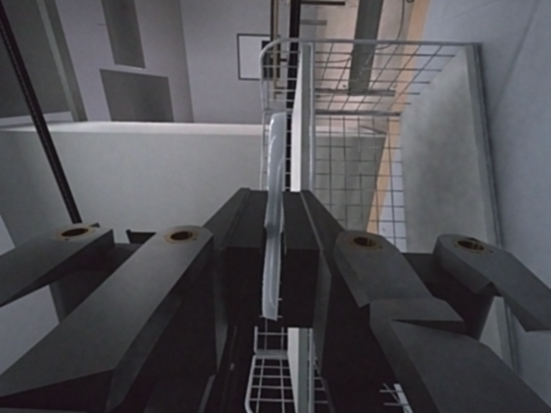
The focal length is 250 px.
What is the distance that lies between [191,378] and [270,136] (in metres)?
0.089

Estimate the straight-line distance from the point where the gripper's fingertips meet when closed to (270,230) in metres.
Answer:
0.007

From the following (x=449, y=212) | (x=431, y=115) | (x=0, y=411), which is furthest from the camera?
(x=431, y=115)

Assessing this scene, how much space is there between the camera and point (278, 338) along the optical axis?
1.246 metres

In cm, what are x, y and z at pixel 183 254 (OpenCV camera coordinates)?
(-1.5, 0.8, 4.0)

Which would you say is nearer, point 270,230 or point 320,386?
point 270,230

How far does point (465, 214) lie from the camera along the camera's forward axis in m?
0.275

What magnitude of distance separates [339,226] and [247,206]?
0.032m

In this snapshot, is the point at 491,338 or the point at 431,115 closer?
the point at 491,338

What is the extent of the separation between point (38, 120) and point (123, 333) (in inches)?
59.65

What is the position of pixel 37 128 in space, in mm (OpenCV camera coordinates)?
(-1044, -342, 1101)

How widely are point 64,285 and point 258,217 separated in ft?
0.148

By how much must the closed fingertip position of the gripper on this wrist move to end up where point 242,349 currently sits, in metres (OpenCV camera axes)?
(-0.155, 0.663, 1.061)

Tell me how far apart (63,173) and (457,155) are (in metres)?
1.551

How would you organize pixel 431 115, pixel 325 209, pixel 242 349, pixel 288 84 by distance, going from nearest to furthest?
pixel 325 209 < pixel 431 115 < pixel 288 84 < pixel 242 349

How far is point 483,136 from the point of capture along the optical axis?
0.869ft

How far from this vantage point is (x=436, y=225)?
1.065ft

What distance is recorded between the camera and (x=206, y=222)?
0.066 m

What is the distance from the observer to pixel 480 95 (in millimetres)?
274

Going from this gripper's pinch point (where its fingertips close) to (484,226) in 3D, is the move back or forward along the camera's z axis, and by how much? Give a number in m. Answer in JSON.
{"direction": "forward", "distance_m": 0.143}

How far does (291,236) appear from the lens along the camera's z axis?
62 millimetres

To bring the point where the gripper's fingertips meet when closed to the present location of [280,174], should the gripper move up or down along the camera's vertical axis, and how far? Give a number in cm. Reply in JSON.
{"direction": "up", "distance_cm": 1.8}

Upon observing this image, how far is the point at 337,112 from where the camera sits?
0.431 meters

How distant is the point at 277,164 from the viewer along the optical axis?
106 mm

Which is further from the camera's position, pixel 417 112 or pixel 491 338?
pixel 417 112

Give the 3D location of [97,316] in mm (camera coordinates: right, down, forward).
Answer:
(-19, 12, 27)
